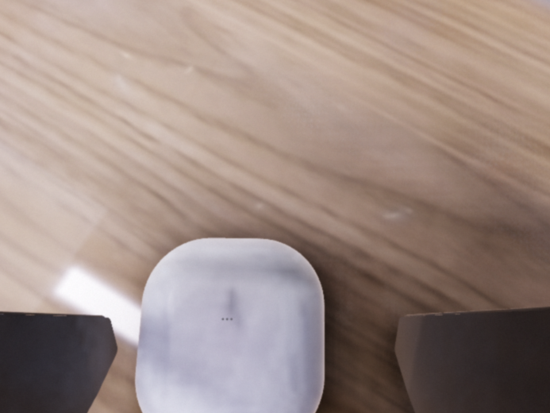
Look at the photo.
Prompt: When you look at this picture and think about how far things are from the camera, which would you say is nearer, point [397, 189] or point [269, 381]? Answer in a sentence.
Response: It's point [269, 381].

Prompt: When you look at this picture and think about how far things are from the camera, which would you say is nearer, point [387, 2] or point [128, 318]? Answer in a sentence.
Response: It's point [128, 318].

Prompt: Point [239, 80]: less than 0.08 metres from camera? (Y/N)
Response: N

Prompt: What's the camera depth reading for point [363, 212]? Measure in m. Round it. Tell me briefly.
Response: About 0.13 metres.

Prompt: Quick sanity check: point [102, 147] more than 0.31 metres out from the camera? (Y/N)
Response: N

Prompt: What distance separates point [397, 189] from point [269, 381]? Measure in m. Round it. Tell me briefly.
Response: Close to 0.07 metres.

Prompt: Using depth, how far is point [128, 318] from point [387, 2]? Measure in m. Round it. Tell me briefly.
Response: ~0.13 metres

